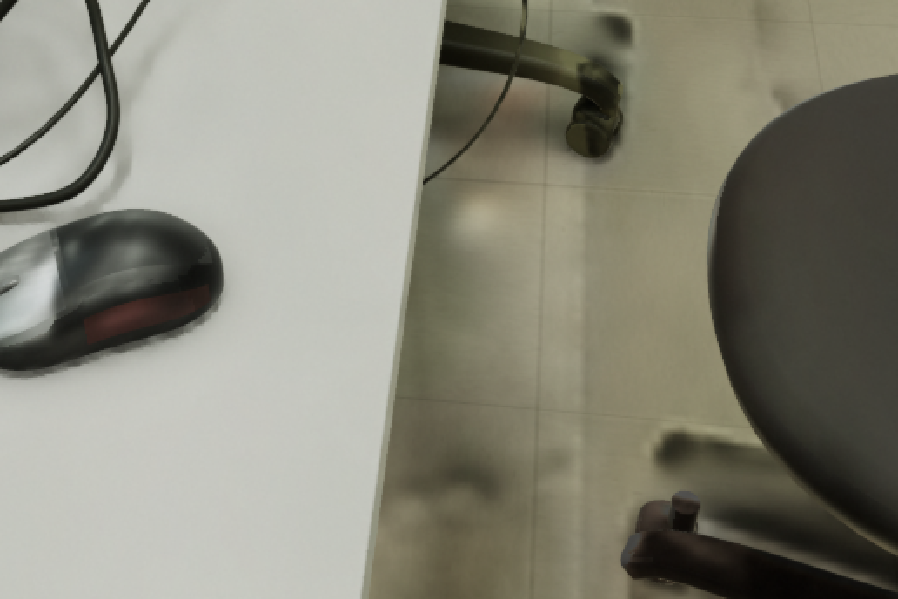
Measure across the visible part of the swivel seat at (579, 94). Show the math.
Actual span ≈ 13.8 cm
Endpoints: (539, 41), (614, 139)
Span in pixels = √((614 − 539)² + (139 − 41)²) = 123 px
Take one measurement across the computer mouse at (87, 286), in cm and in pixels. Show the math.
Actual span ≈ 5.8 cm
Endpoints: (68, 222), (106, 348)
Span in pixels = √((106 − 68)² + (348 − 222)²) = 132 px
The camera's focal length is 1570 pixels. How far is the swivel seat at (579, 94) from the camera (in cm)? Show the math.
Depth = focal length × actual span ÷ span in pixels = 1570 × 13.8 ÷ 123 = 176.1 cm
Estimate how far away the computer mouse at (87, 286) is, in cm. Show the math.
Depth = focal length × actual span ÷ span in pixels = 1570 × 5.8 ÷ 132 = 69.0 cm
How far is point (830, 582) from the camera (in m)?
1.193
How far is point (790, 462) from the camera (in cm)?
91.3
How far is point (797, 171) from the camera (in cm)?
103.5
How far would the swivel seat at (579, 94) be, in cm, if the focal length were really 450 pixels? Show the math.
Depth = focal length × actual span ÷ span in pixels = 450 × 13.8 ÷ 123 = 50.5 cm
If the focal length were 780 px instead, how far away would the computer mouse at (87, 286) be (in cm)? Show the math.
Depth = focal length × actual span ÷ span in pixels = 780 × 5.8 ÷ 132 = 34.3 cm
